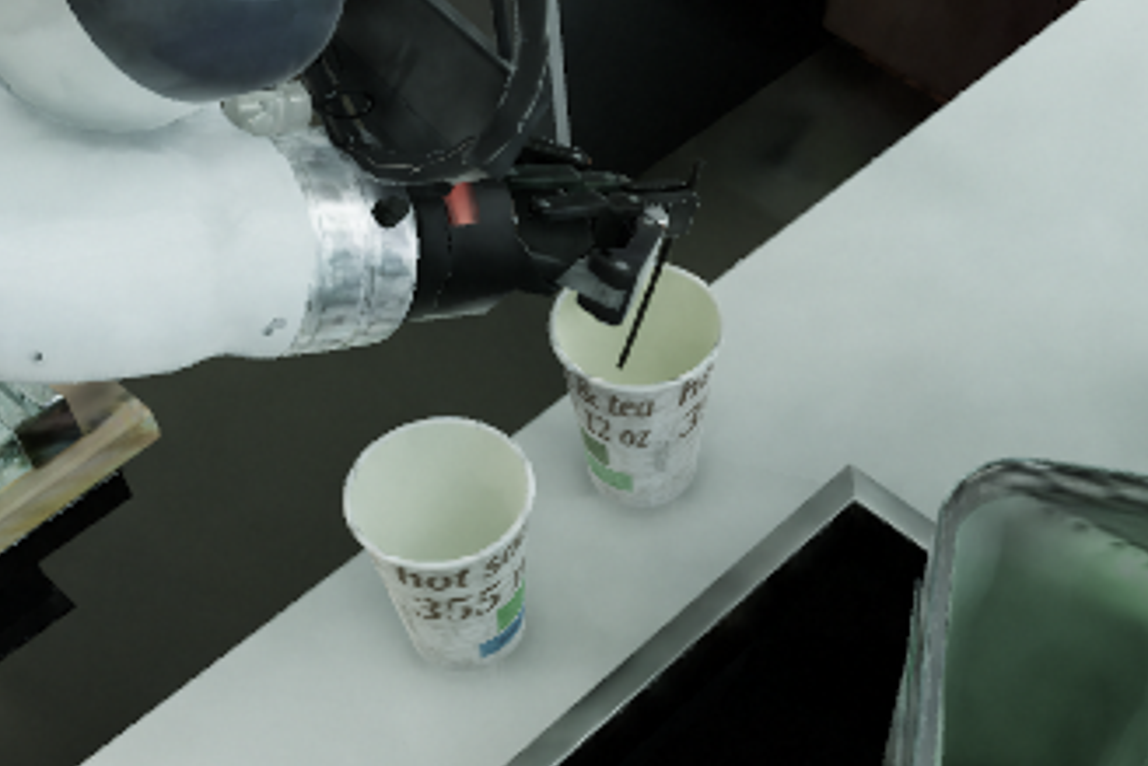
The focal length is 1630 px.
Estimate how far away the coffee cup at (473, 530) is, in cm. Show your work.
Actual size ≈ 8.3 cm
Endpoints: (382, 580), (531, 499)
Apparent size = sqrt((531 - 382)^2 + (580 - 499)^2) = 170 px
Depth = focal length * actual size / apparent size = 1630 * 8.3 / 170 = 79.6 cm
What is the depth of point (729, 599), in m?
0.855
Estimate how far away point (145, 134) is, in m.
0.577
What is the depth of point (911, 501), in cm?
89.3
